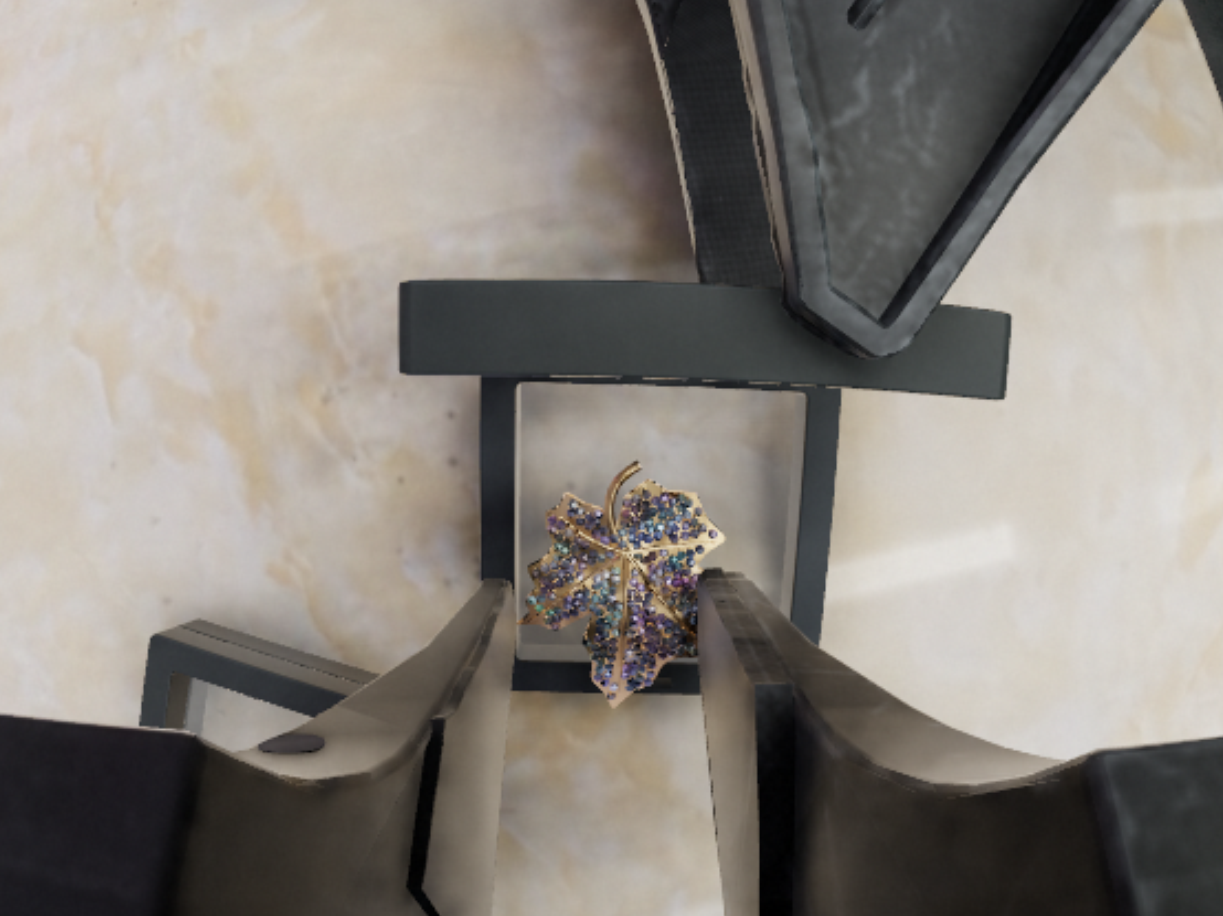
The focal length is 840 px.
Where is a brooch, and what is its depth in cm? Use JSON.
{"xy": [632, 577], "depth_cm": 14.6}
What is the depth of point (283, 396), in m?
0.180
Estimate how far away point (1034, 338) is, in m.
0.174
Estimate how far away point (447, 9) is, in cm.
16.9
